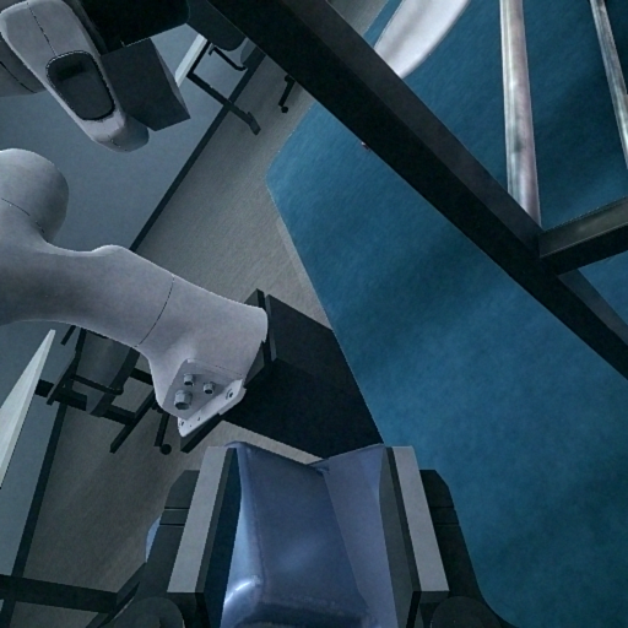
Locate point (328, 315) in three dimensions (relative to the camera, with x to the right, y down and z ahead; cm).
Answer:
(1.7, 0.2, 58.6)

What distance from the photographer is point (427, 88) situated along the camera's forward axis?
647 millimetres

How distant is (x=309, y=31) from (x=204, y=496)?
4.01 inches

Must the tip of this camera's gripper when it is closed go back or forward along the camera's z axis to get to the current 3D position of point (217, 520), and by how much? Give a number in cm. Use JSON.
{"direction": "back", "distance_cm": 2.0}

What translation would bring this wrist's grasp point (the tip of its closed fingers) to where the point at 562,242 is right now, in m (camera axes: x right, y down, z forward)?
(0.077, -0.065, 0.028)

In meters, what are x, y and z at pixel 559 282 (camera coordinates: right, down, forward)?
(0.080, -0.010, 0.160)

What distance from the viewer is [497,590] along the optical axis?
298 millimetres

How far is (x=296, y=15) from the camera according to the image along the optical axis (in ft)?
0.33

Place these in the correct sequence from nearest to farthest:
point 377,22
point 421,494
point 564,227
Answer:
point 421,494
point 564,227
point 377,22

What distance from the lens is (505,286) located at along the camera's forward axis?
1.305 ft

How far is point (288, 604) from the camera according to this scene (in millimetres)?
460

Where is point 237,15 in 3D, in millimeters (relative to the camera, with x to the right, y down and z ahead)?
(-16, -62, 103)

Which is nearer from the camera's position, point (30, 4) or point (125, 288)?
point (30, 4)

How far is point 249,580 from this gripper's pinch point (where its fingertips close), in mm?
389

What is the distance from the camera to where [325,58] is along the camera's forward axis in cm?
10.7

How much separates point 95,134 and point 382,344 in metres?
0.32

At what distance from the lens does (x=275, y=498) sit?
0.55 m

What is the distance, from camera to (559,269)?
0.513ft

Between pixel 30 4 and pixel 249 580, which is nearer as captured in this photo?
pixel 30 4

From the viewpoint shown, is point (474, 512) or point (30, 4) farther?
point (474, 512)

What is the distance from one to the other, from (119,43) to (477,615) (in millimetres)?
289

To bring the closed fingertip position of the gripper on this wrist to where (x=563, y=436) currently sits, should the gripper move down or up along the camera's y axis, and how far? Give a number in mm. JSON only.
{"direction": "down", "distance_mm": 34}

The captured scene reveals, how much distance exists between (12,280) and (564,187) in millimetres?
520

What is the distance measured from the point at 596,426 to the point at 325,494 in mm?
388

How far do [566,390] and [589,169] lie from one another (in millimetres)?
183

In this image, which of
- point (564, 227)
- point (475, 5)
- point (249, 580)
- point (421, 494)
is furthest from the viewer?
point (475, 5)

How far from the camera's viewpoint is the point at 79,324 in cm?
58.6
